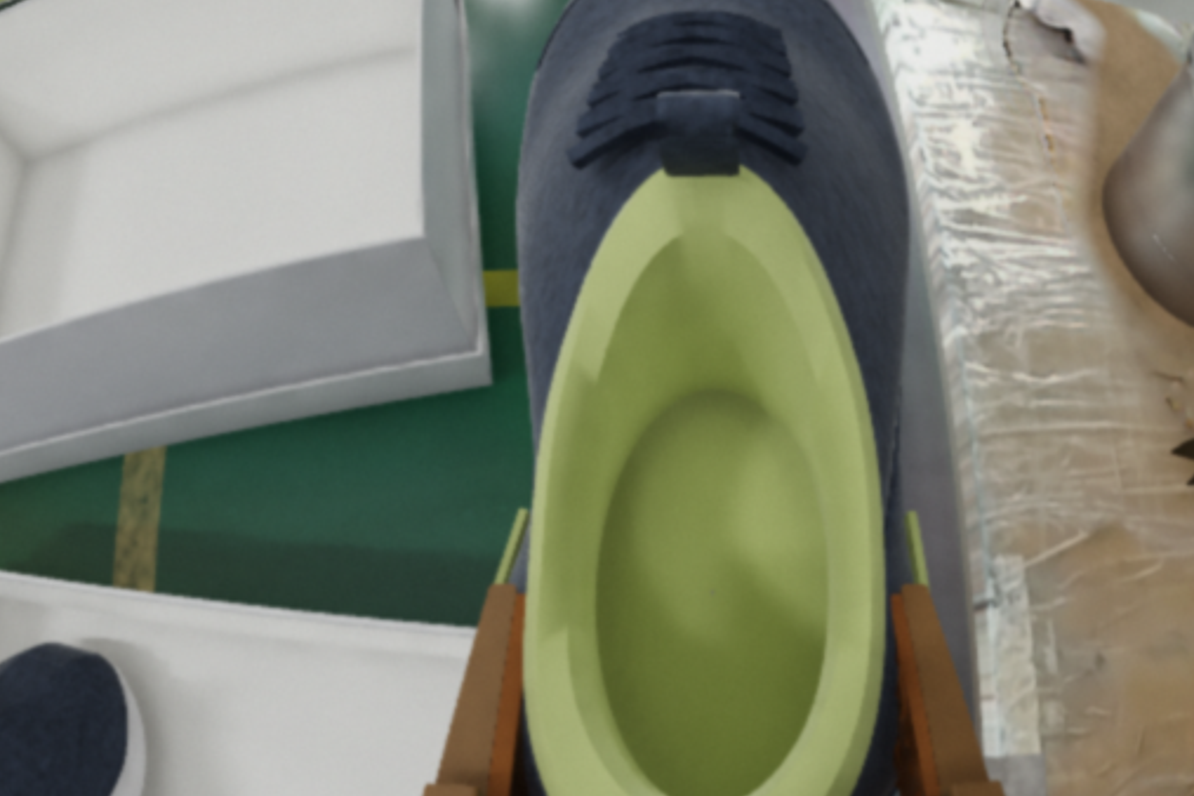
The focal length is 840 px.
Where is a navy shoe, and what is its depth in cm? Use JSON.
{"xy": [768, 267], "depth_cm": 11.4}
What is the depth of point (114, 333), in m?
0.258
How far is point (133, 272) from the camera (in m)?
0.375
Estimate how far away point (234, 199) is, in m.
0.388
